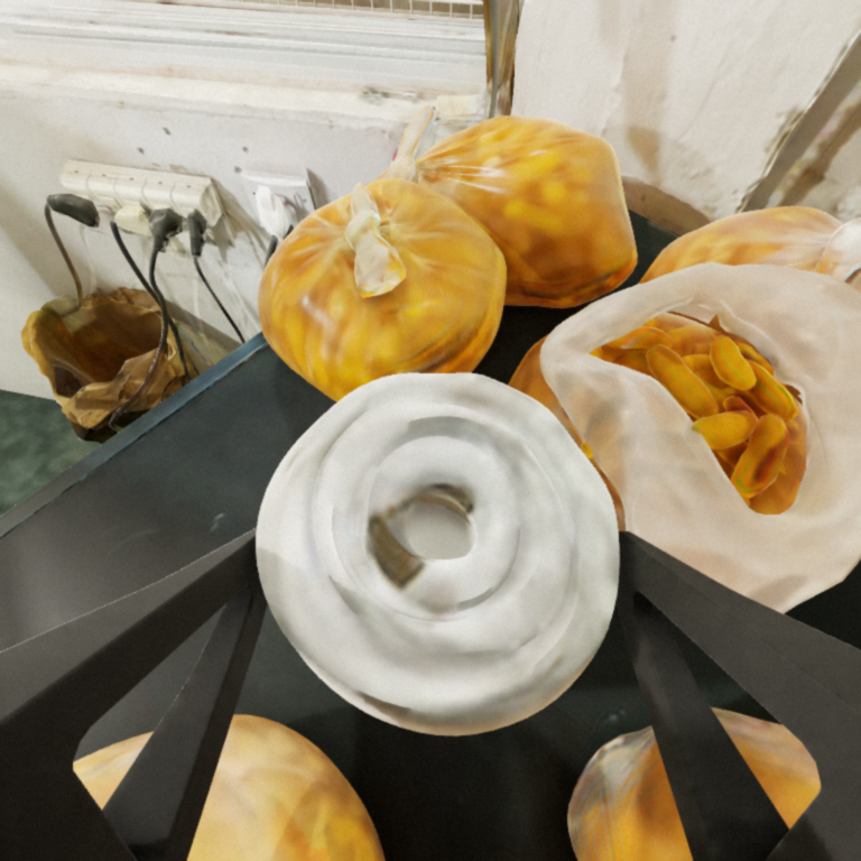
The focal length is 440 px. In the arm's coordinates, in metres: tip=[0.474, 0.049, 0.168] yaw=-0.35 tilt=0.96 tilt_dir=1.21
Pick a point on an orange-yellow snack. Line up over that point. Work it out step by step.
Orange-yellow snack: pixel (760, 459)
Where the gripper would land: (439, 608)
Gap right in the picture ≈ 0.130 m
Gap up in the picture ≈ 0.047 m
Picture right, in the arm's axes = (cos(yaw), sin(yaw)) = (cos(-0.35), sin(-0.35)) = (0.939, -0.343)
Picture up, in the arm's axes = (-sin(yaw), cos(yaw)) = (0.343, 0.939)
Move = gap right · picture right + gap up · picture up = 0.130 · (0.939, -0.343) + 0.047 · (0.343, 0.939) = (0.138, 0.000) m
Goal = tip + move = (0.474, 0.049) + (0.138, 0.000) = (0.612, 0.049) m
Distance to move = √(0.138² + 0.000²) = 0.138 m
Already lined up (within 0.02 m)? 0.138 ≥ 0.02, so no
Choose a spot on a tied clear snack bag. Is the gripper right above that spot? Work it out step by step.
Tied clear snack bag: pixel (542, 178)
Where the gripper would land: (439, 608)
Gap right in the picture ≈ 0.062 m
Gap up in the picture ≈ 0.242 m
Picture right, in the arm's axes = (cos(yaw), sin(yaw)) = (cos(-0.35), sin(-0.35)) = (0.939, -0.343)
Picture up, in the arm's axes = (-sin(yaw), cos(yaw)) = (0.343, 0.939)
Move = gap right · picture right + gap up · picture up = 0.062 · (0.939, -0.343) + 0.242 · (0.343, 0.939) = (0.141, 0.206) m
Goal = tip + move = (0.474, 0.049) + (0.141, 0.206) = (0.615, 0.255) m
Distance to move = √(0.141² + 0.206²) = 0.250 m
Lined up (within 0.02 m)? 0.250 ≥ 0.02, so no
